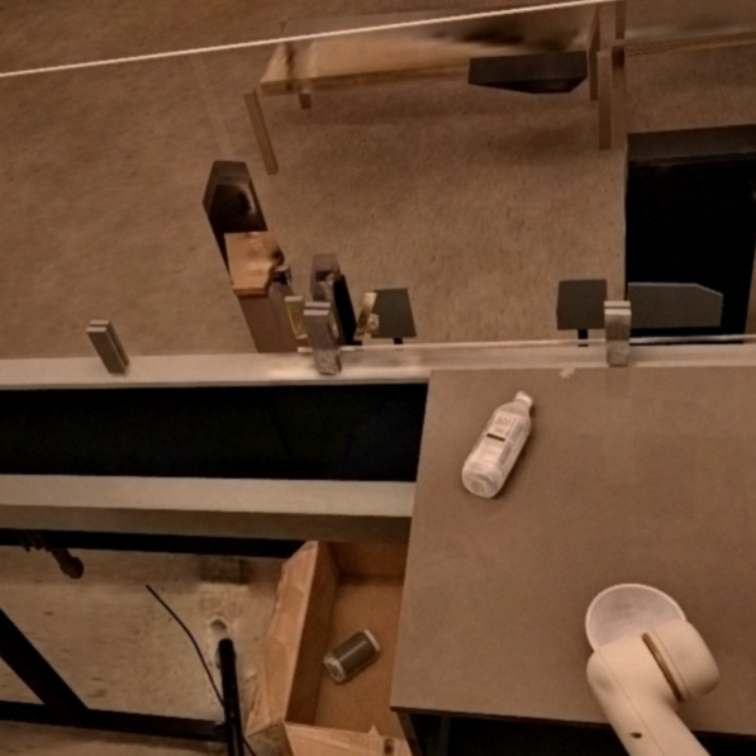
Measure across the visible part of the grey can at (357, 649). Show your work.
True size: about 12.6 cm
Edge pixels: (329, 671), (374, 638)
Apparent size = sqrt((374 - 329)^2 + (671 - 638)^2) = 56 px
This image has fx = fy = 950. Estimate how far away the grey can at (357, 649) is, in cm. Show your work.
Distance = focal length * true size / apparent size = 950 * 12.6 / 56 = 213.8 cm
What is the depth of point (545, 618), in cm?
138.2
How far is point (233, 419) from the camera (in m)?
2.053
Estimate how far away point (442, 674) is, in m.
1.358
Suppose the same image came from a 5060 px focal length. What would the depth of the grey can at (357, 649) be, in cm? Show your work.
Distance = focal length * true size / apparent size = 5060 * 12.6 / 56 = 1138.5 cm
